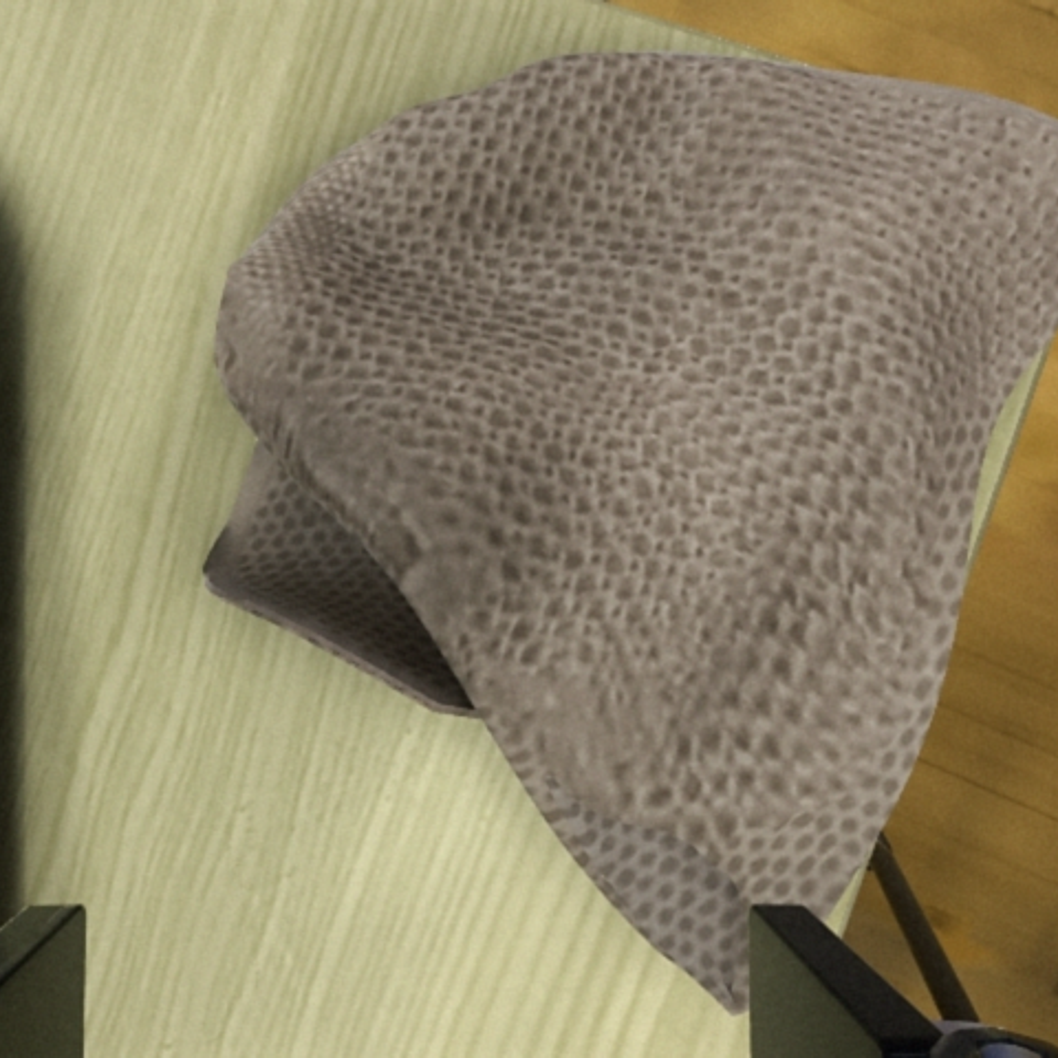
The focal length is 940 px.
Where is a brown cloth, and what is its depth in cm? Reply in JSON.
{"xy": [708, 444], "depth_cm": 18.1}
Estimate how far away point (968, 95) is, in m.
0.195
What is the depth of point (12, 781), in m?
0.234
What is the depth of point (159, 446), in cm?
22.9
